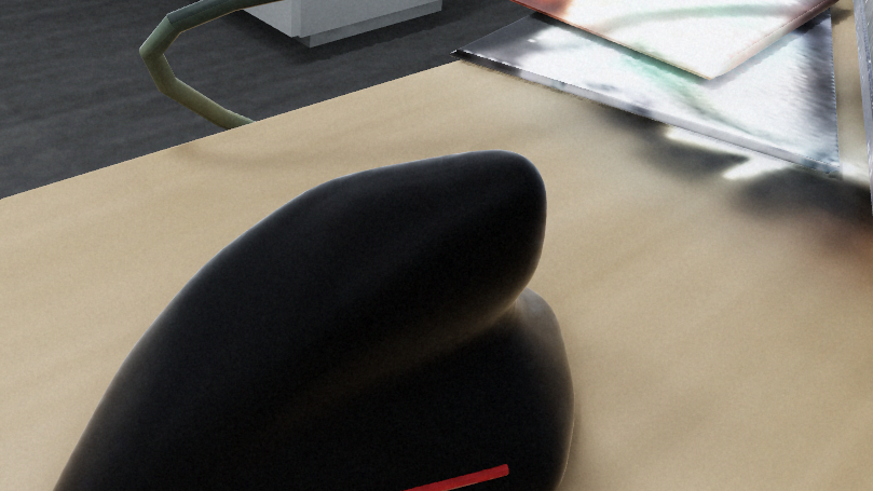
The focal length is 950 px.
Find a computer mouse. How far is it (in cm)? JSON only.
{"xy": [397, 417], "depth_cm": 16.1}
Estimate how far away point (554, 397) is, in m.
0.19
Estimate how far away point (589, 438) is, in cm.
19.6
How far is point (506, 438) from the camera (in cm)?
17.3
